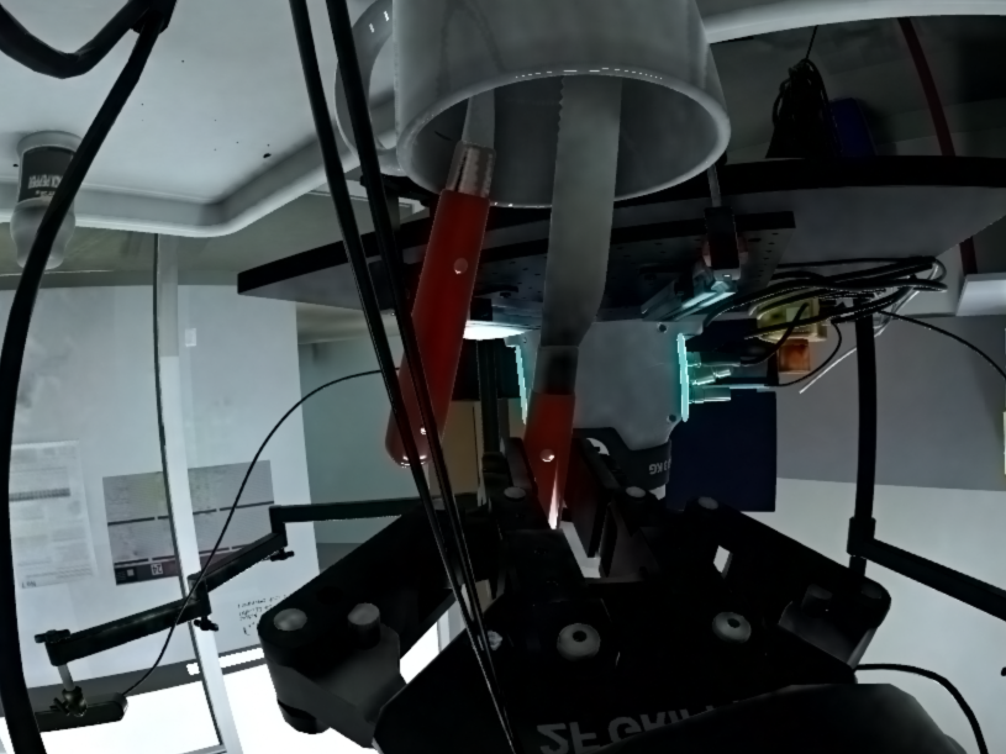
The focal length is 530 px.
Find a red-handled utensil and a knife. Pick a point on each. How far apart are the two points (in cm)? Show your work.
Red-handled utensil: at (442, 339), depth ≈ 15.1 cm
Knife: at (570, 304), depth ≈ 14.2 cm
Difference in the image plane ≈ 3.7 cm
Depth difference = 15.1 − 14.2 = 0.9 cm
Distance = √(difference in the image plane² + depth difference²) = √(3.7² + 0.9²) = 3.8 cm
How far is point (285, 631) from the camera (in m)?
0.079
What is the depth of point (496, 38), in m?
0.080
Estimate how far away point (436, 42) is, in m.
0.088
